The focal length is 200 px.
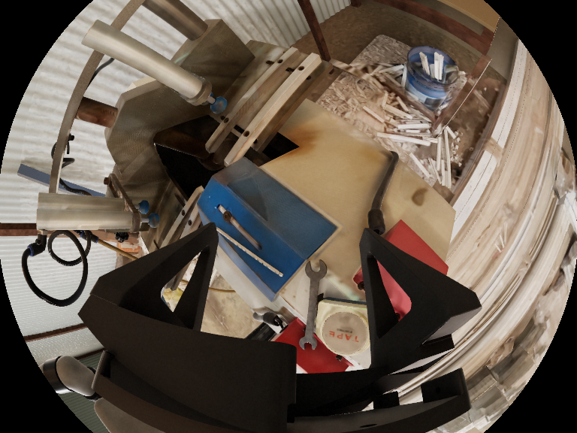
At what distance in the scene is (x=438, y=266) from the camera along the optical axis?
19.2cm

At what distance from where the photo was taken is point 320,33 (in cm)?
85.8

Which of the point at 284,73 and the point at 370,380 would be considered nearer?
the point at 370,380

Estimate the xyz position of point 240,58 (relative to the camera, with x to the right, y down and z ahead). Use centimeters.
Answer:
(-9.8, -32.0, 31.0)

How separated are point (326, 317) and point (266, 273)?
0.305 ft

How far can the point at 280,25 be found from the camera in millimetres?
1133

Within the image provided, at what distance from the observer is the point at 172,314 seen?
6.8 cm

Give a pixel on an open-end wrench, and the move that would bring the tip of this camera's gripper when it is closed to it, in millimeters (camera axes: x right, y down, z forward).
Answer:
[308, 334], offset (24, 134, 97)

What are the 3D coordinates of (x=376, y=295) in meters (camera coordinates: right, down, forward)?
(0.047, 0.042, 0.094)

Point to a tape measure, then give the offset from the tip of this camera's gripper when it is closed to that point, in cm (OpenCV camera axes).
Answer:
[351,316], offset (6.0, 8.6, 5.4)

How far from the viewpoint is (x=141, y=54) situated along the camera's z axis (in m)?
0.110

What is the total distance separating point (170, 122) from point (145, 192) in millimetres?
165

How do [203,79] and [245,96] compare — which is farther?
[245,96]

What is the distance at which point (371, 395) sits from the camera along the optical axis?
6.2cm

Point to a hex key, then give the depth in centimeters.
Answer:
(269, 266), 23.6 centimeters

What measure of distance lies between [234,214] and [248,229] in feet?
0.096

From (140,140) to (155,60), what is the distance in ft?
0.690

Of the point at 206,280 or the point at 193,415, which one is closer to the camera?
the point at 193,415

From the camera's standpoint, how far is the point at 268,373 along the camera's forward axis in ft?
0.105

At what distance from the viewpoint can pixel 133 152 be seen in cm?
28.6
